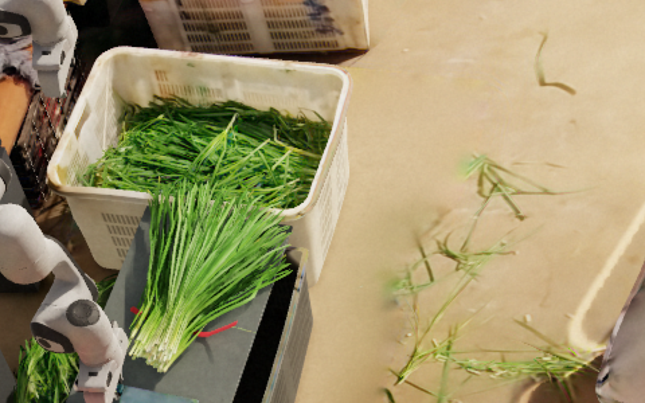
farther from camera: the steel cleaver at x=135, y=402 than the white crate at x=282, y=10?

Nope.

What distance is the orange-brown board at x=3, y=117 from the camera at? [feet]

16.1 feet.

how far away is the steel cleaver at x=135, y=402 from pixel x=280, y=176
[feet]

2.6 feet.

